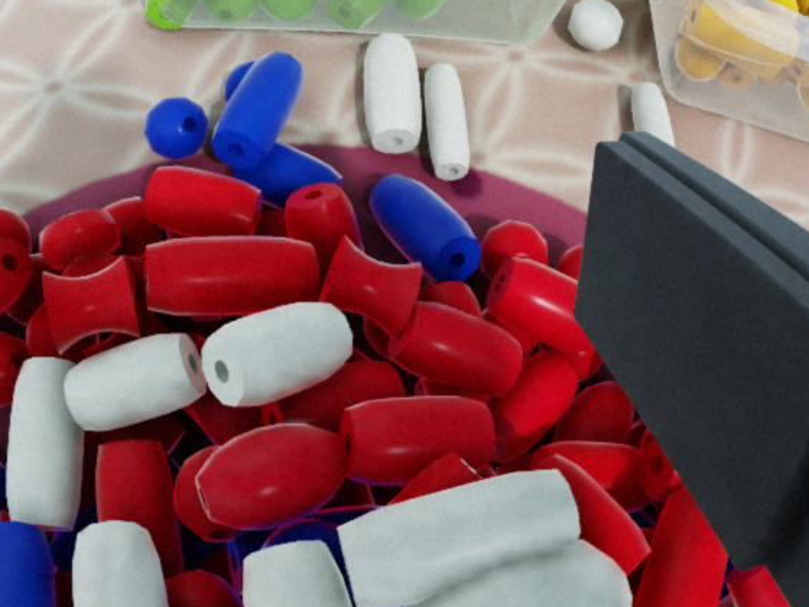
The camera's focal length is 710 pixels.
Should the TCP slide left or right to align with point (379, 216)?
right
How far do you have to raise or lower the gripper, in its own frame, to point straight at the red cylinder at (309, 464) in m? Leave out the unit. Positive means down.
+0.041
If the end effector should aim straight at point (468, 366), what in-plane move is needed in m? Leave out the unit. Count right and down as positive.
[+0.034, +0.042]
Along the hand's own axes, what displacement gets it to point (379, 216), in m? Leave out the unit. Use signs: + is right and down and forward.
[+0.024, +0.030, +0.078]
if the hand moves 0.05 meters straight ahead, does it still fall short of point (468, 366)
No
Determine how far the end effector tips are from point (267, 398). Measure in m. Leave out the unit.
0.043
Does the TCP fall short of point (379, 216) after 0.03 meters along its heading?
Yes
